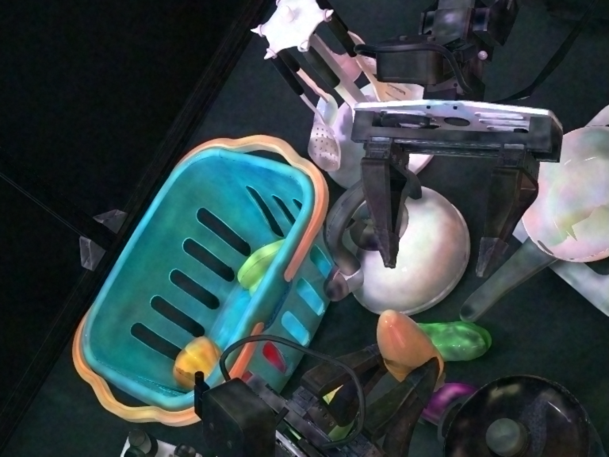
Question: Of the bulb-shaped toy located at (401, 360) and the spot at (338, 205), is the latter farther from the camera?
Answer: yep

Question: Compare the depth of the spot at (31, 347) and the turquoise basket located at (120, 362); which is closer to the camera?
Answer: the turquoise basket located at (120, 362)

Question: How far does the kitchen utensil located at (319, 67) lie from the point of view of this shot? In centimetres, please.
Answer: 101.4 cm

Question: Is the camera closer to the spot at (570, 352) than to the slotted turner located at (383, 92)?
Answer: yep

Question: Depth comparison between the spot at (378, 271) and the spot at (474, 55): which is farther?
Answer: the spot at (378, 271)

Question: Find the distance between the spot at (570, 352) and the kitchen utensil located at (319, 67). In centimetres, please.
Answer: 33.1 cm

